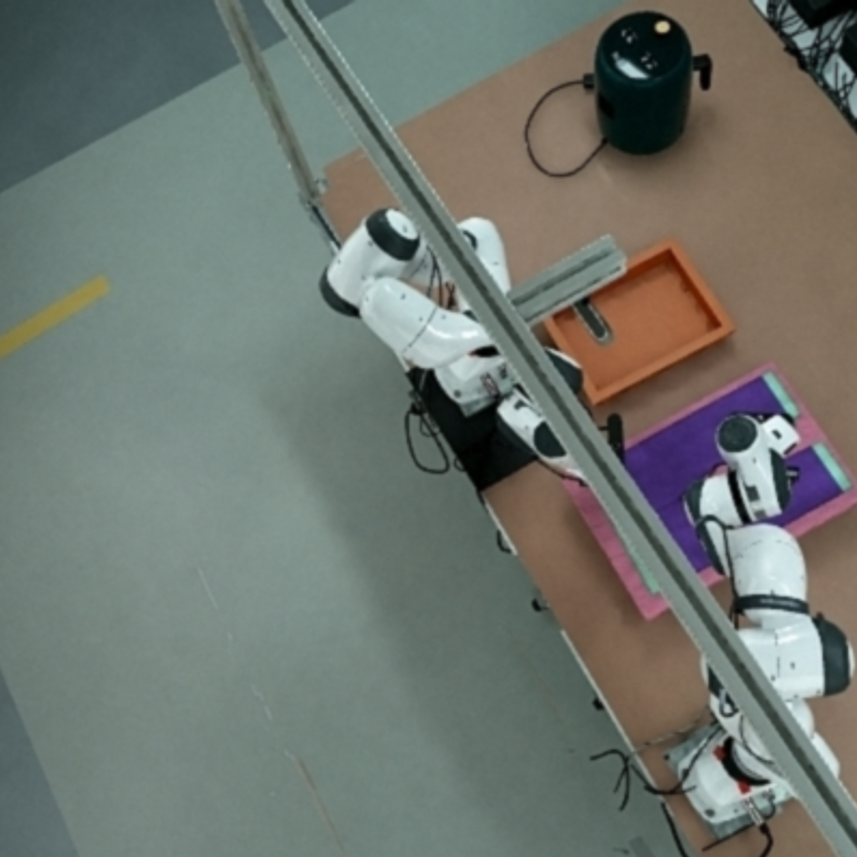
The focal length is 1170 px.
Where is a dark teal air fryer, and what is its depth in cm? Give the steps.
Location: (627, 85)
Opposite edges: (653, 11), (653, 154)
Size in the image = 154 - 11 = 143 px
Actual size ≈ 31.6 cm
Distance from the camera = focal length × actual size / size in the image = 1170 × 31.6 / 143 = 258.5 cm
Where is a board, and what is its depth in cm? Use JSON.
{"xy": [806, 427], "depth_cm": 247.5}
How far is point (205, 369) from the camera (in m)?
3.613
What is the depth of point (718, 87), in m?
2.860
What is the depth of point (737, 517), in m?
2.008
